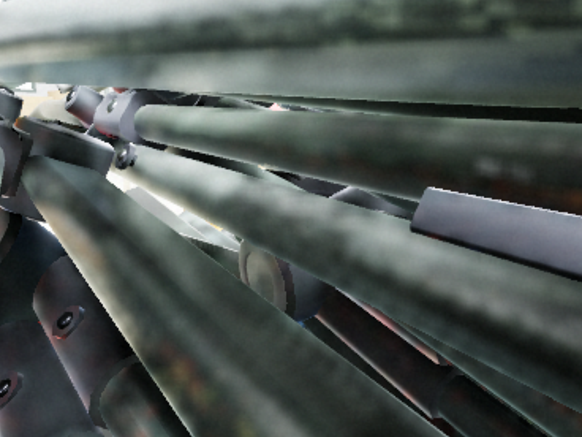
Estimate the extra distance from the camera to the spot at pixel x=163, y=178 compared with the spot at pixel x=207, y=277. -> 6.1 centimetres
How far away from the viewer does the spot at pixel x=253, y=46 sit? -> 4.4 centimetres
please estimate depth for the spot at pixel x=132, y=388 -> 10.0 centimetres
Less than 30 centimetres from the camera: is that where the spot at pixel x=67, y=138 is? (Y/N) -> Y
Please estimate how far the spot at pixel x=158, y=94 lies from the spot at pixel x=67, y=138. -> 5.9 centimetres
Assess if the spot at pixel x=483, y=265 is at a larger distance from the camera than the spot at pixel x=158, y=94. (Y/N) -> N
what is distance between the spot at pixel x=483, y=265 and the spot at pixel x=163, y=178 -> 11.2 centimetres
